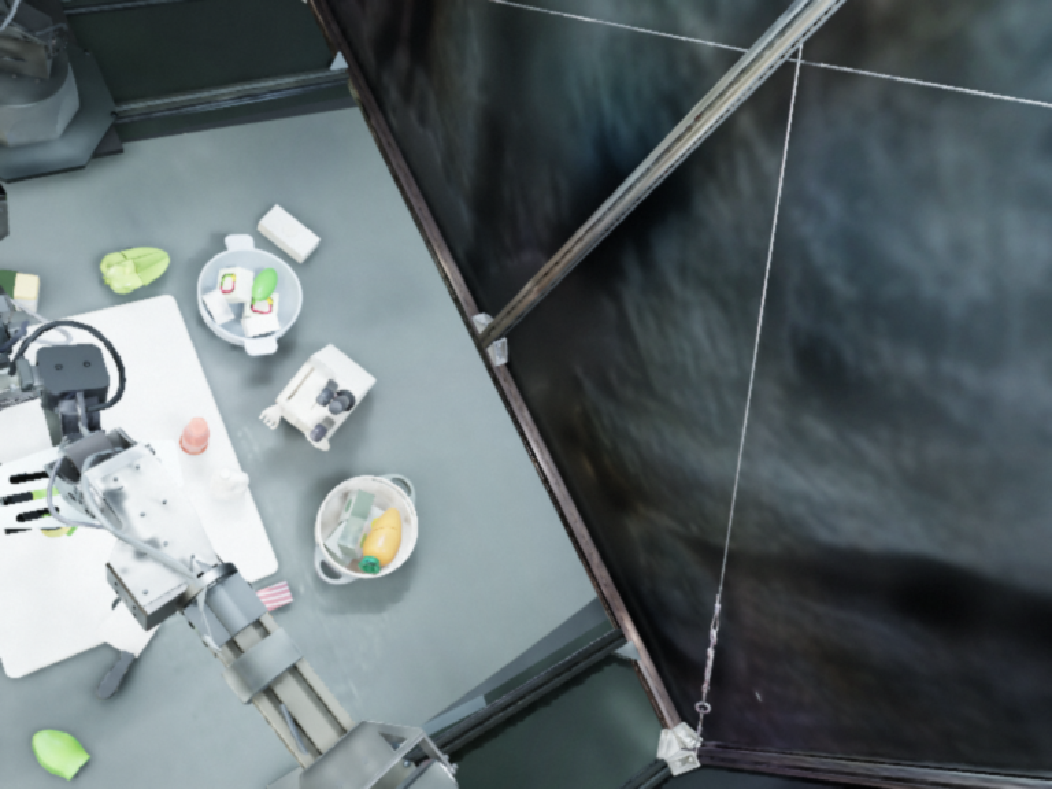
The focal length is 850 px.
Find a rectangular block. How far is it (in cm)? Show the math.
Position in the image: (280, 223)
Edge pixels: (265, 216), (310, 251)
Size in the image = √((310 − 265)² + (251 − 216)²) = 57 px
True size ≈ 7.1 cm
Distance from the camera = focal length × true size ÷ size in the image = 850 × 7.1 ÷ 57 = 105.9 cm
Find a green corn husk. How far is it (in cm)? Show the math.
Position in the image: (55, 745)
Edge pixels: (36, 733), (78, 769)
Size in the image = √((78 − 36)² + (769 − 733)²) = 55 px
True size ≈ 5.5 cm
Distance from the camera = focal length × true size ÷ size in the image = 850 × 5.5 ÷ 55 = 85.0 cm
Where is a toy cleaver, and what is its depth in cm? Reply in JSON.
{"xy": [115, 629], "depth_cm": 89.3}
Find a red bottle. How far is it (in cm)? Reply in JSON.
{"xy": [197, 434], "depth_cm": 91.6}
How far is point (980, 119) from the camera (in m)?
0.55
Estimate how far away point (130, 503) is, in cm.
57.5
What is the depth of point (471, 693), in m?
1.03
